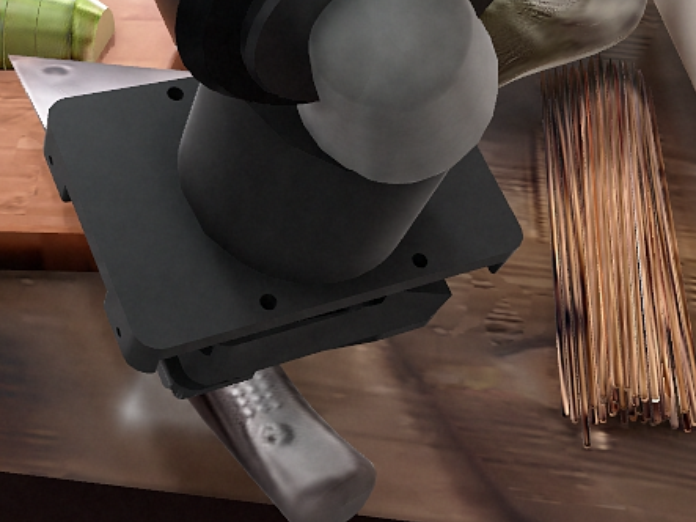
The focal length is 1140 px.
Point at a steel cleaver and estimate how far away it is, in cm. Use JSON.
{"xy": [300, 480], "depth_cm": 29.8}
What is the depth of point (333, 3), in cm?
15.5
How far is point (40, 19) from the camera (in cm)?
54.4
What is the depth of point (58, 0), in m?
0.55
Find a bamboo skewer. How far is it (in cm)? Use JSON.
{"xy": [608, 275], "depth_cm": 47.3}
